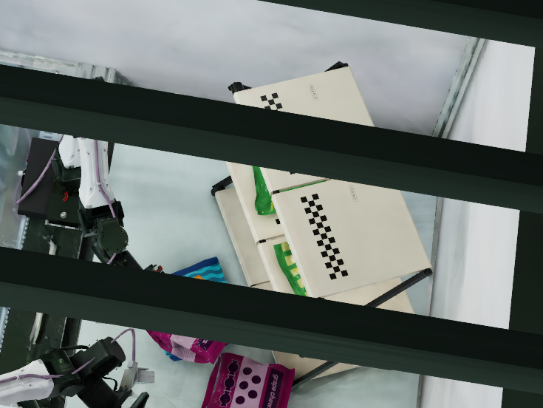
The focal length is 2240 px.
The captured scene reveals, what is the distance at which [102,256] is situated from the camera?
4.476m

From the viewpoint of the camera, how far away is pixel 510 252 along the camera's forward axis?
3.816m

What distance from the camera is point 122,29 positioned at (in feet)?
15.710

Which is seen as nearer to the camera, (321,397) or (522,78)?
(522,78)

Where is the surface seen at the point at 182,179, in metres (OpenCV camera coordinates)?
(-0.190, -0.053, 4.810)

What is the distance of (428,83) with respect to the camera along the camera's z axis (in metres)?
4.814

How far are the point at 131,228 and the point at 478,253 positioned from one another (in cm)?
87.6

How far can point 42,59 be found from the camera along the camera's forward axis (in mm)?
4918

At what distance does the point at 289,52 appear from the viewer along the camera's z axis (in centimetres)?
478.2

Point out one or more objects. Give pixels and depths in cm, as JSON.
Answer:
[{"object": "purple candy bag", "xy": [249, 383], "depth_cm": 451.8}]

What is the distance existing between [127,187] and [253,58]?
38.9 centimetres

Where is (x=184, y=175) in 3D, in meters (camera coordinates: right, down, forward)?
(-0.187, -0.061, 4.815)

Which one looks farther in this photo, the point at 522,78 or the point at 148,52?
the point at 148,52

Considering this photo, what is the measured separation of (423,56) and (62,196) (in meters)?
0.817

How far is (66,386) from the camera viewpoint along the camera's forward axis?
419.6 cm

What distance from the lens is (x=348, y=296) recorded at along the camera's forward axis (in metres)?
4.462

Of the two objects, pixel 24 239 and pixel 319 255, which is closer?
pixel 319 255

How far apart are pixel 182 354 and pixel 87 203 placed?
0.354 meters
